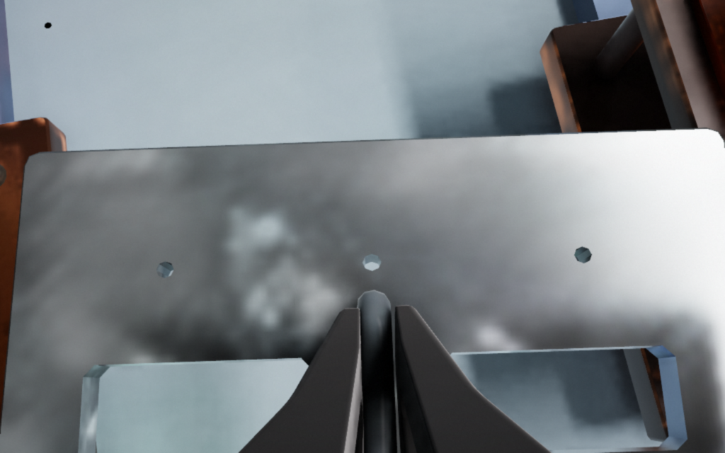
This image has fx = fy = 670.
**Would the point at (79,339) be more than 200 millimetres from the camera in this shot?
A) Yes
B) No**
B)

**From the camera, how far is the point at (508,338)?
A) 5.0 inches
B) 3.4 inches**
A)

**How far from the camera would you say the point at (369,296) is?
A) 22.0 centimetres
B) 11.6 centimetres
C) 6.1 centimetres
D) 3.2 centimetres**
B)

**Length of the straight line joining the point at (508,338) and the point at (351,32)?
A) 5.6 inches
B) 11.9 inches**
B)

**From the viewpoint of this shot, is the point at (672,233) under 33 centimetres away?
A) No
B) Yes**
B)

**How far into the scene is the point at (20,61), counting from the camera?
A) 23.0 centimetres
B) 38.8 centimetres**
B)

